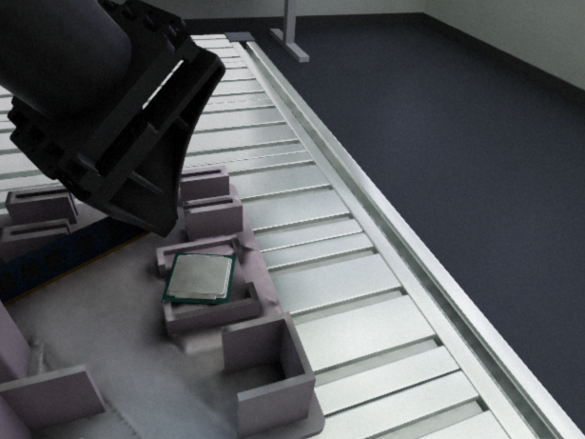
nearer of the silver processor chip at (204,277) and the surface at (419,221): silver processor chip at (204,277)
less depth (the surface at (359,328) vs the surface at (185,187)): surface at (359,328)
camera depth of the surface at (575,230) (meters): 1.543
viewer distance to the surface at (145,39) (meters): 0.198
